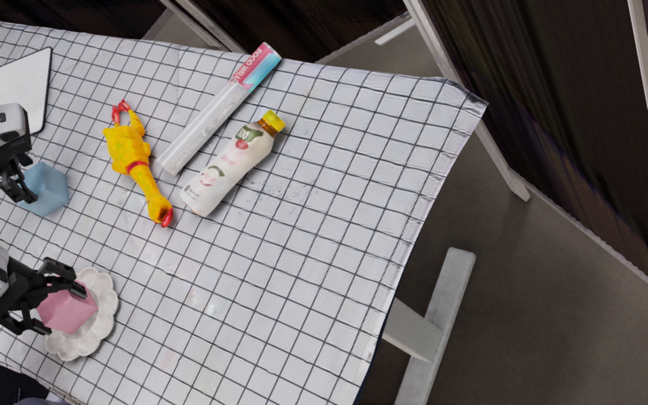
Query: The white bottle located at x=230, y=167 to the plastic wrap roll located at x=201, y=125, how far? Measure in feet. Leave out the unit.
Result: 0.4
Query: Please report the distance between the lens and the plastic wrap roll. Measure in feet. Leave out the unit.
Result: 4.7
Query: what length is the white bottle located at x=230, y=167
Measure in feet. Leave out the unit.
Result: 0.7
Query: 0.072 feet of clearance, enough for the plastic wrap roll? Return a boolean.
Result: false
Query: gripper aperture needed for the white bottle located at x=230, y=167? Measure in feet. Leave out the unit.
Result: 0.2
